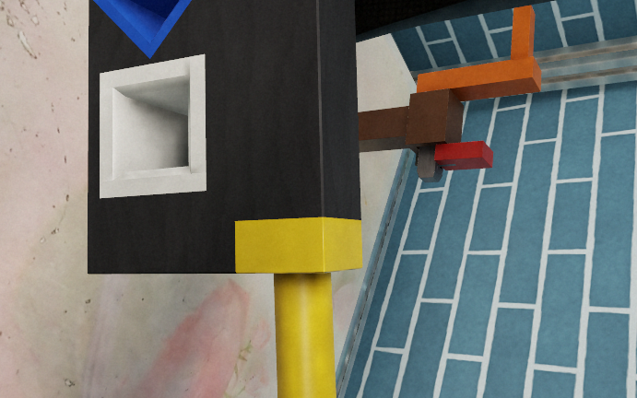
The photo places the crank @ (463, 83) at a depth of 431 millimetres.
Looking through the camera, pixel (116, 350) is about 382 millimetres away.
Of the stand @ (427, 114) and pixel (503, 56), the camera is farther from pixel (503, 56).
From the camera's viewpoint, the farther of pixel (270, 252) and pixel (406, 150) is pixel (406, 150).
